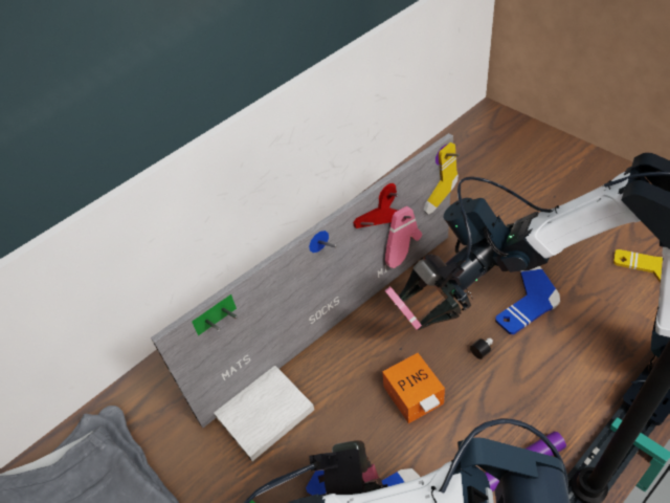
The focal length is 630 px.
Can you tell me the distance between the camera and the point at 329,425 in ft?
3.72

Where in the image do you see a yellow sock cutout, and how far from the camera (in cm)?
(628, 258), 130.8 cm

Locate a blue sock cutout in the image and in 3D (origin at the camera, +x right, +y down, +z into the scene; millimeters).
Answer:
(534, 299), at (403, 96, 1264)

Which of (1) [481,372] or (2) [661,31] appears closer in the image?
(1) [481,372]

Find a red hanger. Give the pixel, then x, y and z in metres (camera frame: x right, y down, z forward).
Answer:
[376,217], at (0.076, -0.063, 1.154)

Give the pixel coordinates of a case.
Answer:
[400, 381]

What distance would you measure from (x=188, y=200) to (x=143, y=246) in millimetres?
116

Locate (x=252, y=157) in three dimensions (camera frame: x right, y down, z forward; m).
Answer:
(-0.159, -0.181, 1.208)

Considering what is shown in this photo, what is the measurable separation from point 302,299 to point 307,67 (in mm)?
612

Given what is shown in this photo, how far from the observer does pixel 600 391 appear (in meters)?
1.13

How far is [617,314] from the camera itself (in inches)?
48.41

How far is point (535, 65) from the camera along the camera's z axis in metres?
1.56

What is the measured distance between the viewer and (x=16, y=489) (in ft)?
3.51

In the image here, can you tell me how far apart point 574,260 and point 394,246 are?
405 millimetres

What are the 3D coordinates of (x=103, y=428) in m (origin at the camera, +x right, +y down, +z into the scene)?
(-0.429, 0.327, 1.159)

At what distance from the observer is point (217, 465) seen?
1.11m

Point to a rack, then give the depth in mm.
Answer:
(221, 357), 1079 mm

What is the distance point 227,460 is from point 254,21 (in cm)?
86.5

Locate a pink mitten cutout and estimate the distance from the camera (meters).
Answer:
(398, 226), 1.201 meters

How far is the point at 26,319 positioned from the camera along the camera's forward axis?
102.1 centimetres

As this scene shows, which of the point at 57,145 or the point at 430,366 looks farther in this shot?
the point at 430,366

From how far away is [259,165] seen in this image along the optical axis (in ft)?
4.04

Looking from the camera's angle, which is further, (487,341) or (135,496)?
(487,341)
